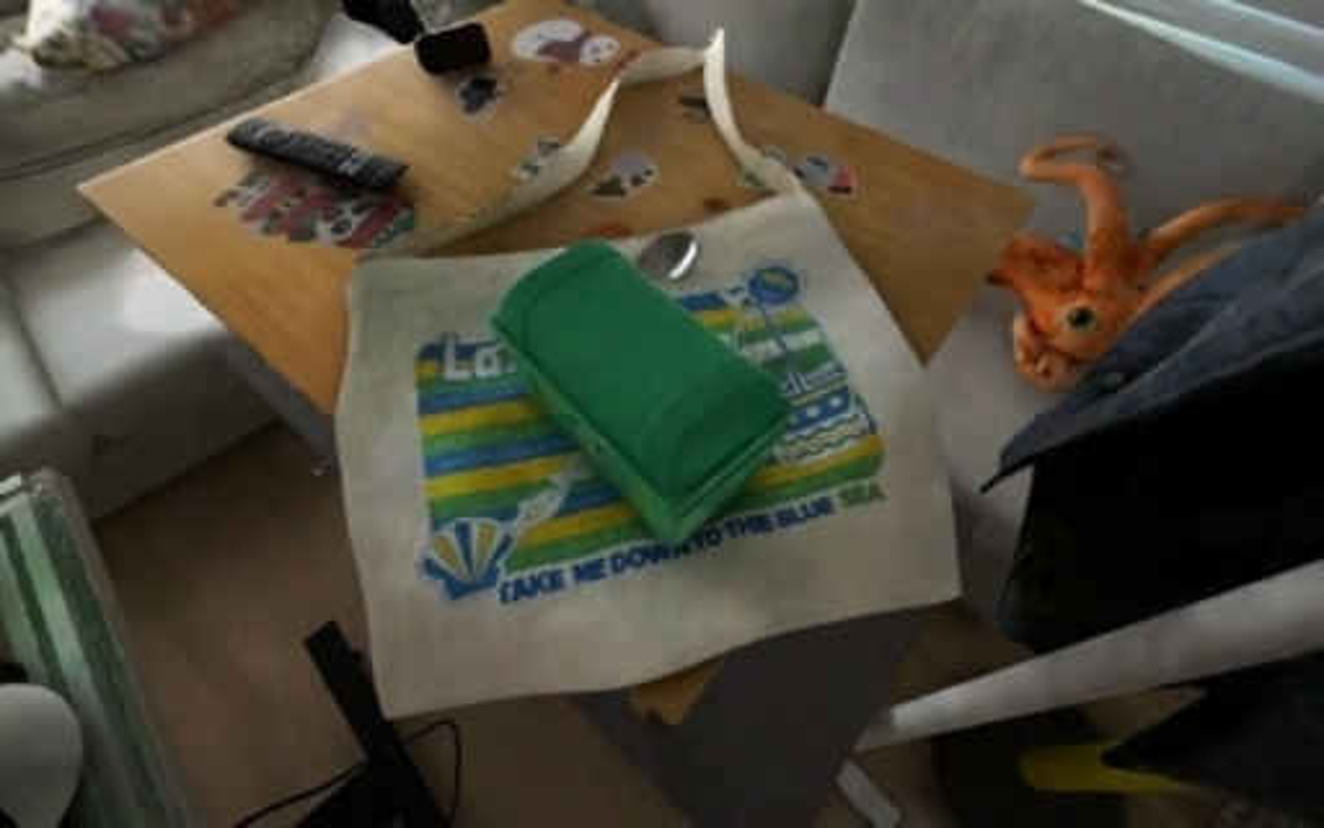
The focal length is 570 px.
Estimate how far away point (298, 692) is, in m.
1.110
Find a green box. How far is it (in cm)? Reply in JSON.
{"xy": [686, 412], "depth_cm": 22.4}
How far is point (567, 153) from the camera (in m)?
0.473
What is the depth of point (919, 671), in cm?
115.8
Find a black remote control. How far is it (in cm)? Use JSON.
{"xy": [257, 133], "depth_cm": 47.1}
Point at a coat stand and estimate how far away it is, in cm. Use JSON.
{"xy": [1154, 655], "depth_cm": 37.5}
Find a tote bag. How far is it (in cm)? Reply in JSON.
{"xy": [435, 503], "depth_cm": 30.6}
